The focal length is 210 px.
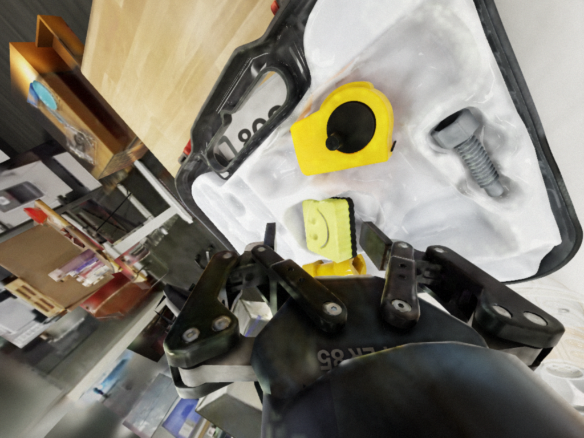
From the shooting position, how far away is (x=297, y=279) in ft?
0.292

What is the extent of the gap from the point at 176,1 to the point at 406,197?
1.210ft

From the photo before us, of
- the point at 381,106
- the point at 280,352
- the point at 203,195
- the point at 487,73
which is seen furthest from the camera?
the point at 203,195

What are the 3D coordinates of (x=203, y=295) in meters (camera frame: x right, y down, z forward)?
(-0.037, 0.032, 0.085)

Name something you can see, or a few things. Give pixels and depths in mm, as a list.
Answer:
- gray bolt [449,138]: 105 mm
- yellow block [323,235]: 178 mm

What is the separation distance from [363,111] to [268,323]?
0.121 meters

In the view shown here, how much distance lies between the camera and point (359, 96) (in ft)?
0.387

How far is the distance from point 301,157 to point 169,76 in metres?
0.330

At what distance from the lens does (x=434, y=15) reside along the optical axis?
93 millimetres

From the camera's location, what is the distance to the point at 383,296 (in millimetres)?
81

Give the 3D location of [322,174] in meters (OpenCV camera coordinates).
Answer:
(0.025, -0.037, 0.171)

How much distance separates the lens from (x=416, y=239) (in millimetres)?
183

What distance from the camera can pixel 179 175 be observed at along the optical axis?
0.229 metres

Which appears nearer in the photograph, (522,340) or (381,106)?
(522,340)

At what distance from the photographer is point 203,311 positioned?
7.8 cm

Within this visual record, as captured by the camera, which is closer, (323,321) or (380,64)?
(323,321)

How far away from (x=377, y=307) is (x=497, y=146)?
105 millimetres

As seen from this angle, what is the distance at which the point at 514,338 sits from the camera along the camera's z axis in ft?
0.249
